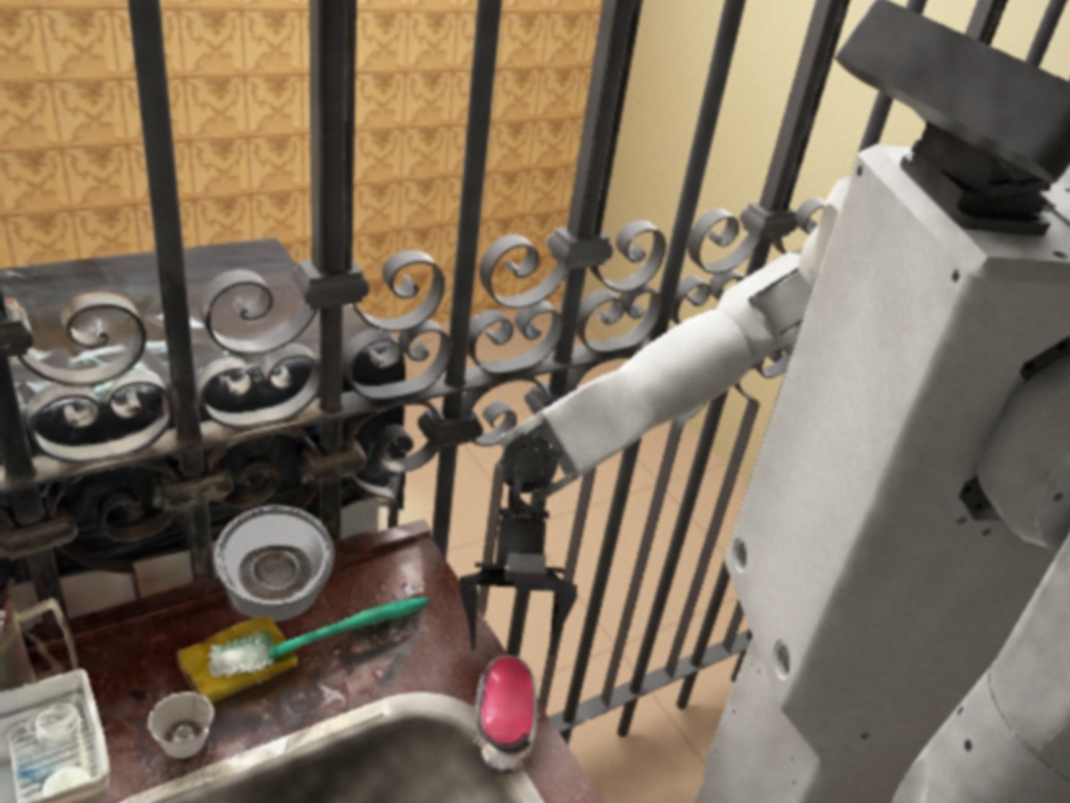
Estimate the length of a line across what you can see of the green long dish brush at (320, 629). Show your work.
Real size: about 24.4 cm
Endpoints: (208, 667), (414, 598)
Size in the image = sqrt((414 - 208)^2 + (667 - 598)^2) = 217 px
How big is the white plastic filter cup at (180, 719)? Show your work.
Real size: about 6.3 cm
Endpoints: (161, 700), (204, 743)
Size in the image = sqrt((204 - 161)^2 + (743 - 700)^2) = 61 px
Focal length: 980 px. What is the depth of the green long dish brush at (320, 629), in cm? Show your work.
Depth = focal length * real size / size in the image = 980 * 24.4 / 217 = 110.2 cm
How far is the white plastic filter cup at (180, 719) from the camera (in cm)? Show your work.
Depth = focal length * real size / size in the image = 980 * 6.3 / 61 = 101.2 cm
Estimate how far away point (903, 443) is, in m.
0.641
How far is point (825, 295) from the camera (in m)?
0.747
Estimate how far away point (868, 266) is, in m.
0.685
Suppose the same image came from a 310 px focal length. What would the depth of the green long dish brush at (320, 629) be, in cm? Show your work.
Depth = focal length * real size / size in the image = 310 * 24.4 / 217 = 34.9 cm
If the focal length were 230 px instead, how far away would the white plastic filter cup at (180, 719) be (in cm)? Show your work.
Depth = focal length * real size / size in the image = 230 * 6.3 / 61 = 23.8 cm
